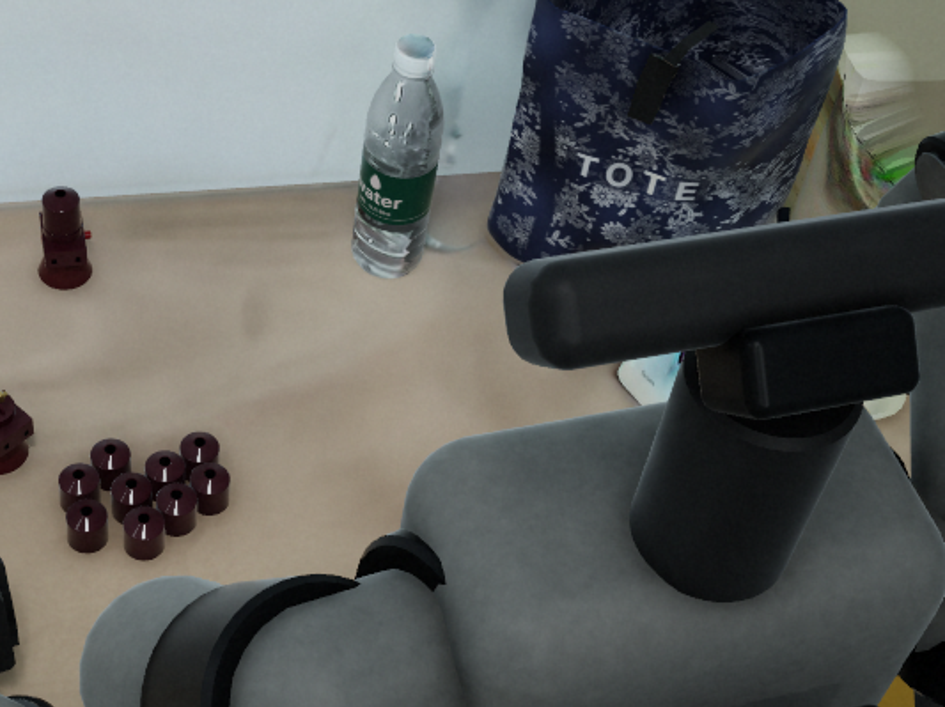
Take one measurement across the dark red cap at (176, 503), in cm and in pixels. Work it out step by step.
True span ≈ 3.9 cm
Edge pixels: (176, 484), (176, 536)
Span in the image = 536 - 484 = 52 px
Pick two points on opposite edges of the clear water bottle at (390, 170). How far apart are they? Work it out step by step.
True span ≈ 6.1 cm
Edge pixels: (360, 165), (435, 178)
Span in the image = √((435 - 360)² + (178 - 165)²) = 76 px
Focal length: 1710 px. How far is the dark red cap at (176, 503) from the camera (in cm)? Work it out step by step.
Distance from the camera = focal length × true span / span in the image = 1710 × 3.9 / 52 = 128.2 cm
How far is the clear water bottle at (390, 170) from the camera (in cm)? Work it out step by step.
Distance from the camera = focal length × true span / span in the image = 1710 × 6.1 / 76 = 137.2 cm
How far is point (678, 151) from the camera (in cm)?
130.8
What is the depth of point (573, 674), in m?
0.60
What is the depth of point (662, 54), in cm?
124.0
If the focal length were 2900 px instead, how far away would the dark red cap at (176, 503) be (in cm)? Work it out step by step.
Distance from the camera = focal length × true span / span in the image = 2900 × 3.9 / 52 = 217.5 cm
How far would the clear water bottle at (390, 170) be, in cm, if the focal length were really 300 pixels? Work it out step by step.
Distance from the camera = focal length × true span / span in the image = 300 × 6.1 / 76 = 24.1 cm
